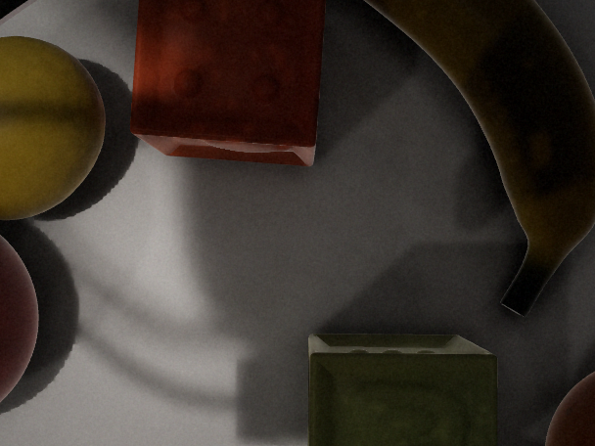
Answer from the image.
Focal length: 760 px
Of point (540, 81) and point (116, 161), nearest the camera position is point (540, 81).
The vector from the yellow fruit @ (22, 125) to point (271, 202) has a length of 90 millimeters.
Seen from the camera, of point (46, 386) and the yellow fruit @ (22, 125) the further one is point (46, 386).
Looking through the camera, the banana @ (508, 68) is about 237 millimeters away.
